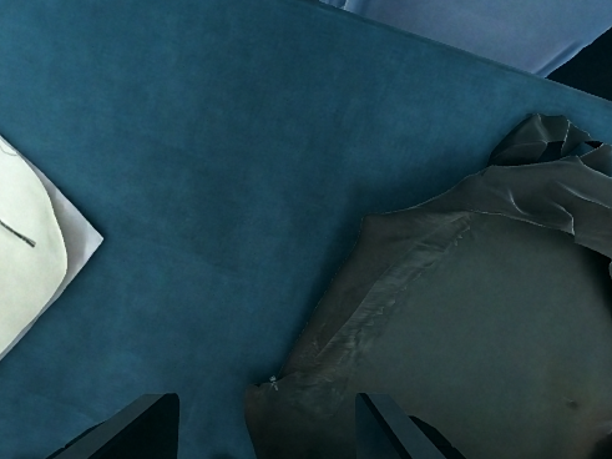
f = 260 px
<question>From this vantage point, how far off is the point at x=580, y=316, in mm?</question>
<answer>Depth: 197 millimeters.</answer>
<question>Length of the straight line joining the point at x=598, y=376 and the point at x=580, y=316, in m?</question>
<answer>Around 0.057 meters, point to point.</answer>
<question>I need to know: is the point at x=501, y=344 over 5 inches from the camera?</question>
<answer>yes</answer>
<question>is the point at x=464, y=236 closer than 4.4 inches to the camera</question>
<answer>no</answer>
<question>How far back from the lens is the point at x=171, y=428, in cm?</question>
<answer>It's roughly 5.3 centimeters from the lens.</answer>
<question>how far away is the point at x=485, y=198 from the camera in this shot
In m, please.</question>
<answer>Its depth is about 0.142 meters.</answer>
